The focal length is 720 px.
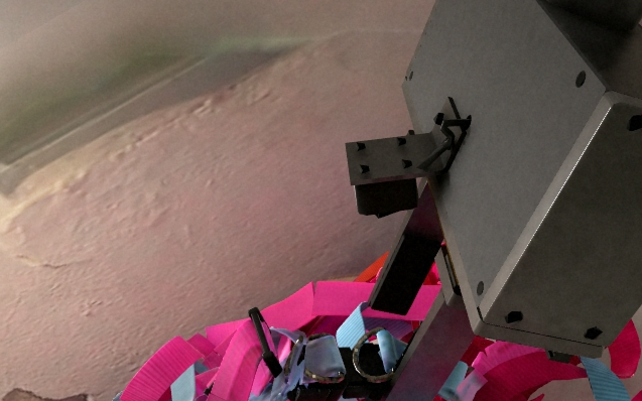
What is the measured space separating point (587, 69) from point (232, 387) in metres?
0.196

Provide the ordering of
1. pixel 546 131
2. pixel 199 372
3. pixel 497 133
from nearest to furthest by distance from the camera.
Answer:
pixel 546 131 → pixel 497 133 → pixel 199 372

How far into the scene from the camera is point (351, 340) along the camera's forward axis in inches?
13.98

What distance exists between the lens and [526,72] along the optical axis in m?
0.217

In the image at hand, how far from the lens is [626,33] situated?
0.733 feet

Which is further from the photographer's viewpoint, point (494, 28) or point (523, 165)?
point (494, 28)

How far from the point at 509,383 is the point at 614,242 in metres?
0.154

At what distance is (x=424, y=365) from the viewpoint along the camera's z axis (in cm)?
29.2

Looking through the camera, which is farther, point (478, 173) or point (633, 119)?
point (478, 173)

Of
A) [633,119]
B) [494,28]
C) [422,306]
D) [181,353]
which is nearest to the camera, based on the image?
[633,119]

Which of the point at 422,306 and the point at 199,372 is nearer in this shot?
the point at 422,306

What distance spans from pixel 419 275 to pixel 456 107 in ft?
0.342

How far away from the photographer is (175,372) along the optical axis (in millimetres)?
412

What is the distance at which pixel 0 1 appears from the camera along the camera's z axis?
490 mm

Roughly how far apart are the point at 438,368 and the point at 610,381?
0.109 metres

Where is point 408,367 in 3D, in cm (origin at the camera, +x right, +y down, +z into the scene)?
(3.6, 6.8, 29.3)

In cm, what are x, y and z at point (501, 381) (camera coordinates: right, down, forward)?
(8.3, 8.4, 33.1)

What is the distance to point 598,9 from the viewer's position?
220 mm

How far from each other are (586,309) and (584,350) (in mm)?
18

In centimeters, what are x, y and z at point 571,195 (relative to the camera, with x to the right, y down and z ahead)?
(6.5, -0.1, 18.4)

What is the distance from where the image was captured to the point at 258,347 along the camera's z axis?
304 millimetres

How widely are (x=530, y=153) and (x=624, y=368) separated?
9.44 inches

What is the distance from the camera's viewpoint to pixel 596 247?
195mm
